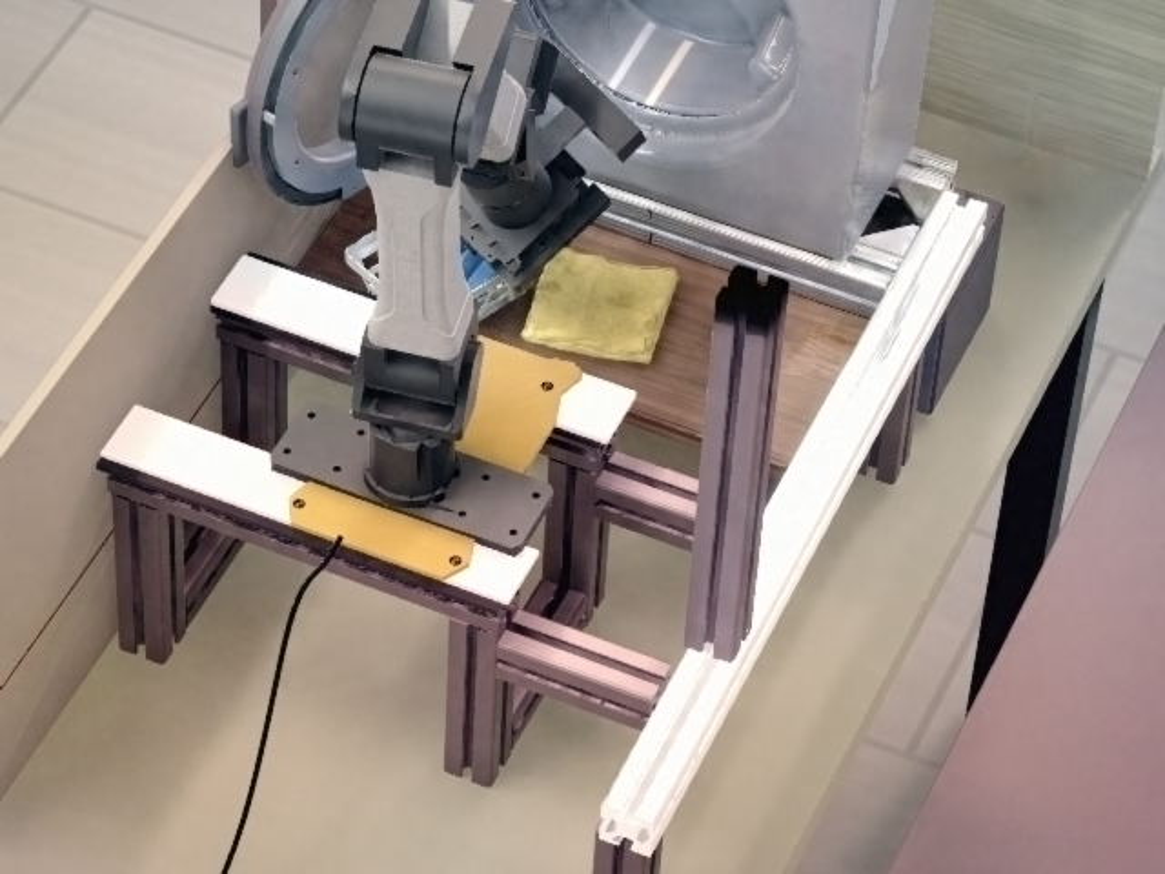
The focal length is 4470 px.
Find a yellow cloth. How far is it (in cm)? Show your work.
Pixel: (567, 286)
Edge pixels: (535, 293), (664, 318)
Size in the image = √((664 - 535)² + (318 - 293)²) = 131 px
Actual size ≈ 10.3 cm
Depth = focal length × actual size / size in the image = 4470 × 10.3 / 131 = 351.5 cm
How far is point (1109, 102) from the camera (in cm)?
377.8
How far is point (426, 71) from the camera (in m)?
2.94
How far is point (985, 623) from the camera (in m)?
4.25
